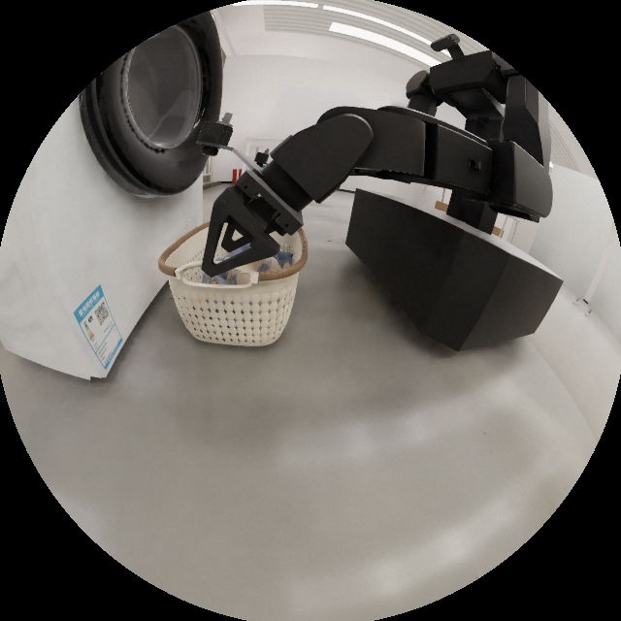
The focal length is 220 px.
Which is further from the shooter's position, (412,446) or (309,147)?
(412,446)

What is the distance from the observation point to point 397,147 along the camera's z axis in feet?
0.466

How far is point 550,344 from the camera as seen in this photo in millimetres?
486

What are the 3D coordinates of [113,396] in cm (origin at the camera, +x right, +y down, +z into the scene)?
(-30.7, 13.3, 22.1)

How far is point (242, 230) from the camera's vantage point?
0.165 m

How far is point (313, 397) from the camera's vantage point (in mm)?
299

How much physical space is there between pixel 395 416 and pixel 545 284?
507mm

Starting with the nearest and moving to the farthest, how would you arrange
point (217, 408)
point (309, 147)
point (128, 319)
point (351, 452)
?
point (309, 147) < point (351, 452) < point (217, 408) < point (128, 319)

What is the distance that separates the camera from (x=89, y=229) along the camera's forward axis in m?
0.163

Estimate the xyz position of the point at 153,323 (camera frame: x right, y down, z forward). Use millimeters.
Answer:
(-320, 27, 366)

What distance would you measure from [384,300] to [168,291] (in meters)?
0.555

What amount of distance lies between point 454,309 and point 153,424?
0.503 metres

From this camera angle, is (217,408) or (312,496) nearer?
(312,496)

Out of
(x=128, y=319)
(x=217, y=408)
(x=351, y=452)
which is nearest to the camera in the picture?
(x=351, y=452)

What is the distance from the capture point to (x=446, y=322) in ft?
1.129

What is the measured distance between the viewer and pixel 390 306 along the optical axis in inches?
20.88

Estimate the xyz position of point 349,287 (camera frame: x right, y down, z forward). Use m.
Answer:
(0.106, -0.061, 0.579)

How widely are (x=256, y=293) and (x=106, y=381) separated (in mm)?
306

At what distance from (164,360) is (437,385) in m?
0.477

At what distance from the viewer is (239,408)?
267 millimetres

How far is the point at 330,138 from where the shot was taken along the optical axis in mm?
132

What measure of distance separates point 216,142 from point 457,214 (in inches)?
26.39

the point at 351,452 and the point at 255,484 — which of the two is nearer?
the point at 255,484
